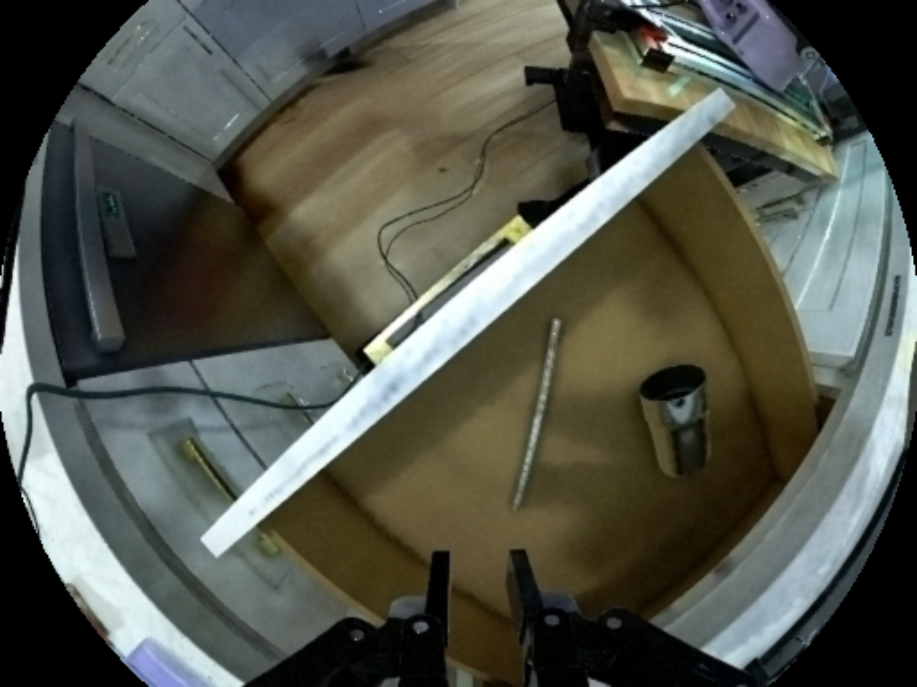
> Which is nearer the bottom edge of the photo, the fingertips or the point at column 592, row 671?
the point at column 592, row 671
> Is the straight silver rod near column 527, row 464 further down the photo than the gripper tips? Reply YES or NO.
NO
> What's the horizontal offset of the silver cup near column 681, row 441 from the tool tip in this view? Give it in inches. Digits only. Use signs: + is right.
+7.5
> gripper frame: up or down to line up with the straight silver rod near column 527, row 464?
down
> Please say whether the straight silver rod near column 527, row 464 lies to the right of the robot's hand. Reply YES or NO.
YES
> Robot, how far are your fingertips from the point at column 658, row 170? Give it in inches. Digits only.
8.3
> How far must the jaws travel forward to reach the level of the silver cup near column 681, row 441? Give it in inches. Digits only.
4.6
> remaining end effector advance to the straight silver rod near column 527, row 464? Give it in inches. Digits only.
6.7
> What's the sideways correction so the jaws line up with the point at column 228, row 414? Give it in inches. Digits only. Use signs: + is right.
-12.4
